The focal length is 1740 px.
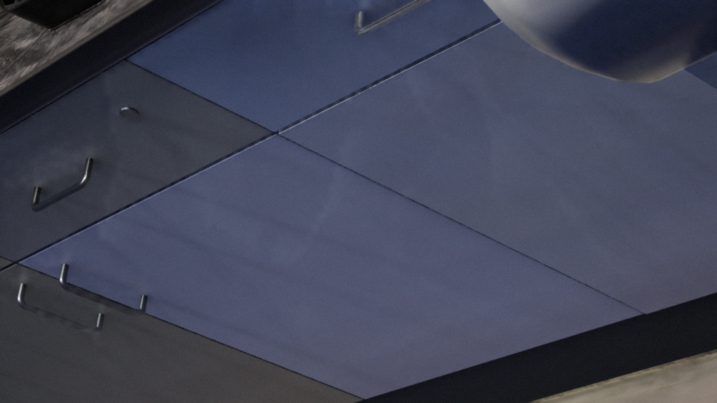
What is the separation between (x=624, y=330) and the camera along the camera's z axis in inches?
77.58

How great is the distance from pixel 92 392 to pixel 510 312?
2.102ft

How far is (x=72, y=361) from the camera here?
7.166 ft

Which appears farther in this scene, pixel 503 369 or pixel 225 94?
pixel 503 369

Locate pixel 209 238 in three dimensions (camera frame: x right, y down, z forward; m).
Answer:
(-0.156, 0.039, 1.824)

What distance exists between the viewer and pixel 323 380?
216.5 cm

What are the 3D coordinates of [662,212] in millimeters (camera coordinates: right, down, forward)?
(292, 10, 1677)

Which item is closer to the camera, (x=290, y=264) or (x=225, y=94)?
(x=225, y=94)

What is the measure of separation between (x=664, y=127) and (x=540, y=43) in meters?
1.098

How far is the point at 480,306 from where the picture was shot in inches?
75.59

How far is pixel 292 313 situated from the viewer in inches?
78.06

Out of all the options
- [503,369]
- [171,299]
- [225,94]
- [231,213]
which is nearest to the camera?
[225,94]

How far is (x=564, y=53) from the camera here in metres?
0.455

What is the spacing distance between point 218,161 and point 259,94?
0.148 metres

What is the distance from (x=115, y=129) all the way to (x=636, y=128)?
480 millimetres

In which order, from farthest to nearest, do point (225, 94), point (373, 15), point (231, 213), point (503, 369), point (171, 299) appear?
point (503, 369), point (171, 299), point (231, 213), point (225, 94), point (373, 15)

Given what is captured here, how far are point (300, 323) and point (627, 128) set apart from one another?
1.956 feet

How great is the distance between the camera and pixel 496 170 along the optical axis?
1.631 m

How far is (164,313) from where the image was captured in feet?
6.621

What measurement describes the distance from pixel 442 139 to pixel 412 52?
0.149 metres

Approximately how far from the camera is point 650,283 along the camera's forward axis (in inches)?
71.76

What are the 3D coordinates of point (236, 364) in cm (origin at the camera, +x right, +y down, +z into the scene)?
(-15.0, 20.1, 214.5)

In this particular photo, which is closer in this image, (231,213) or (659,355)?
(231,213)
